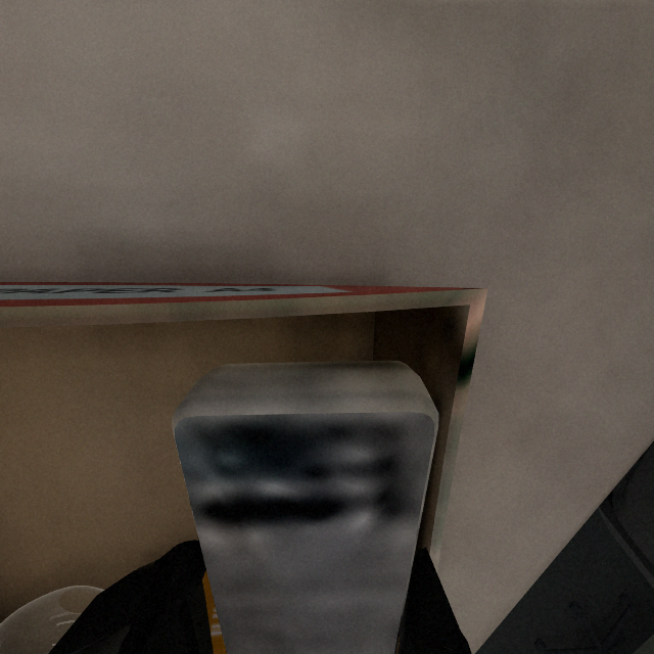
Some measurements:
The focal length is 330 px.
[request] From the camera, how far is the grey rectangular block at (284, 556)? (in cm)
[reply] 7.1 centimetres
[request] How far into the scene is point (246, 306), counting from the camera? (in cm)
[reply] 6.8 centimetres
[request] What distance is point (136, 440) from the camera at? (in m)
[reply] 0.146 metres
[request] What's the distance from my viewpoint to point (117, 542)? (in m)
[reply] 0.165 metres
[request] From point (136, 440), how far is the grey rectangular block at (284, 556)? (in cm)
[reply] 10.6 centimetres
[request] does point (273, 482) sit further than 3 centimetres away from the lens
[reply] yep
